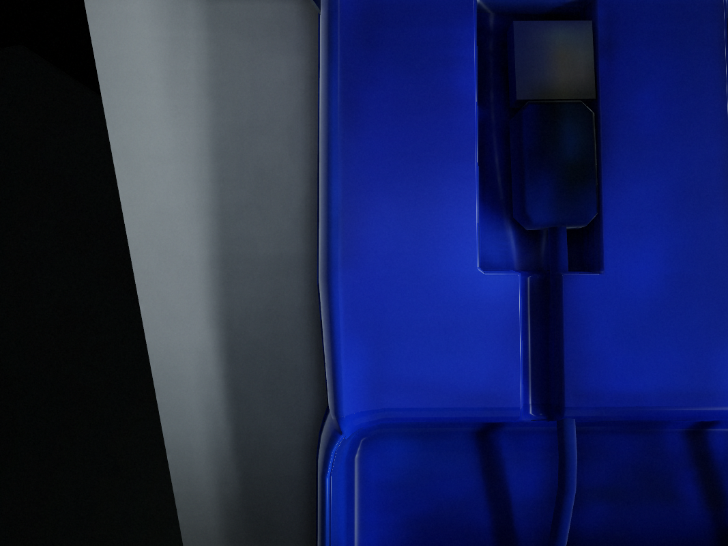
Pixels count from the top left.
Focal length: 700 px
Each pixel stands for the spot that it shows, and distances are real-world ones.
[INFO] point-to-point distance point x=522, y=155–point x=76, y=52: 89.5 cm
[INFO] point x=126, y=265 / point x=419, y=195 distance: 54.5 cm
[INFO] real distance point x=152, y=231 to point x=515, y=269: 6.0 cm
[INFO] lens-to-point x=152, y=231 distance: 11.7 cm
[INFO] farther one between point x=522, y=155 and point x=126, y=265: point x=126, y=265
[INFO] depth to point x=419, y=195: 10.1 cm
